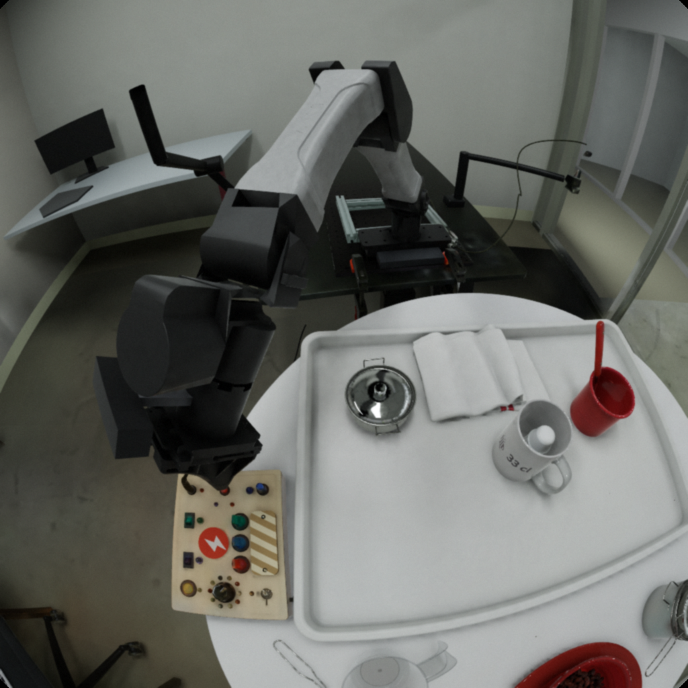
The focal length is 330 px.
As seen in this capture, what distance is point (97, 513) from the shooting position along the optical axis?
3.238 ft

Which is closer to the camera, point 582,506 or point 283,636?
point 283,636

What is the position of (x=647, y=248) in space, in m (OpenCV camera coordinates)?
(1.483, -0.465, 1.087)

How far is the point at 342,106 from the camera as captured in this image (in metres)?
0.240

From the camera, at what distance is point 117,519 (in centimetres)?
98.5

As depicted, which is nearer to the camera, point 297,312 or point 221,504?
point 221,504

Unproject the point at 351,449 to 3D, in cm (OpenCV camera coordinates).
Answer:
(1.0, 14.4, 43.9)

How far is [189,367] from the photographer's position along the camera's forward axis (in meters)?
0.177

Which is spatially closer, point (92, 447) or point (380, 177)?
point (380, 177)

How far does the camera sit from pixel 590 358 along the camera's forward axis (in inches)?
20.23

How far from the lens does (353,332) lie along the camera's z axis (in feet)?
1.774

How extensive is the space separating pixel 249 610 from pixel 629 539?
53.3 cm

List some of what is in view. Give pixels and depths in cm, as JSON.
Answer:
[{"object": "white folded cloth", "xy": [484, 362], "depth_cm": 49.0}, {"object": "silver lid", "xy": [372, 386], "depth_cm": 45.0}, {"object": "silver pot", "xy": [383, 427], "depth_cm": 43.3}, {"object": "red mug", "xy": [611, 406], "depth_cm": 41.8}, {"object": "white mug", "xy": [514, 452], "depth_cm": 35.5}]

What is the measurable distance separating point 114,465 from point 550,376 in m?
1.575

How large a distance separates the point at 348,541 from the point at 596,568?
0.355 metres

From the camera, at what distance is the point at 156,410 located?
0.254 metres

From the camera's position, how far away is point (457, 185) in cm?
81.6

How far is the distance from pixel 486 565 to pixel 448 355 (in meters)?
0.314
